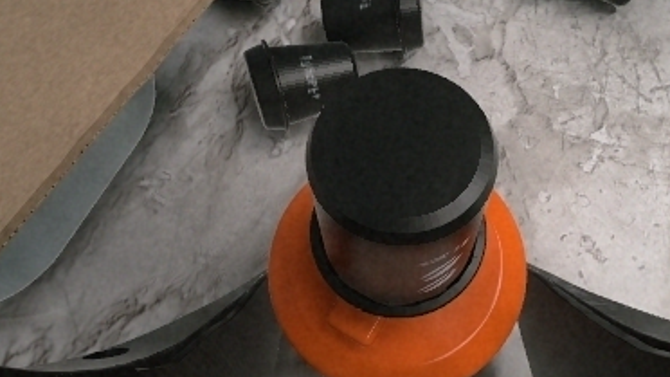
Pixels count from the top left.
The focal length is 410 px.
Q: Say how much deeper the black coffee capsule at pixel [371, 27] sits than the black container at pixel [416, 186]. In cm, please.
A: 13.9
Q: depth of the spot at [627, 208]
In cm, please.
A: 16.1
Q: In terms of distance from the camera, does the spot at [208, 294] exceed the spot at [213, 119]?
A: no
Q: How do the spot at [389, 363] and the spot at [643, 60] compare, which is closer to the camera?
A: spot at [389, 363]
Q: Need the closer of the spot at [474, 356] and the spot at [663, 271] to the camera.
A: spot at [474, 356]
